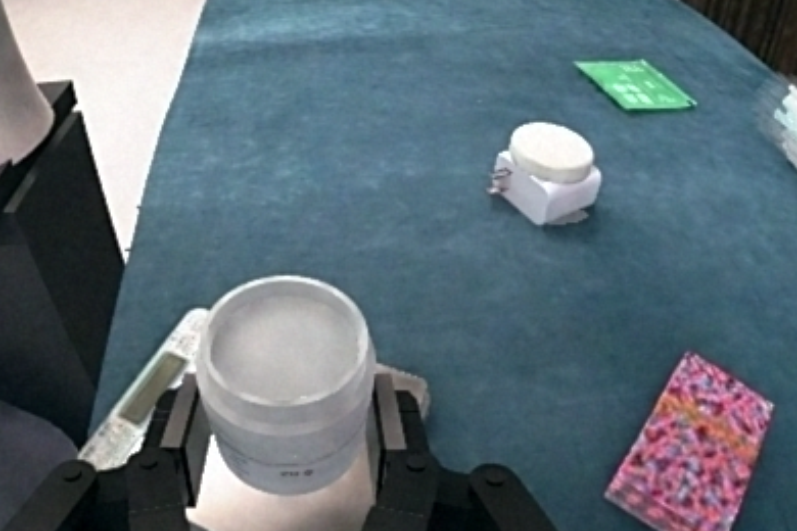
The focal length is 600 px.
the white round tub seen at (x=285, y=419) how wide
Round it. Maybe 0.05 metres.
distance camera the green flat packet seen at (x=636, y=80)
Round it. Close to 0.51 metres.
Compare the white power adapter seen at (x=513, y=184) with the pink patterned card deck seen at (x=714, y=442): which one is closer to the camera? The pink patterned card deck, I think.
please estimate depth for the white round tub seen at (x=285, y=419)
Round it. I'd say 0.14 metres.
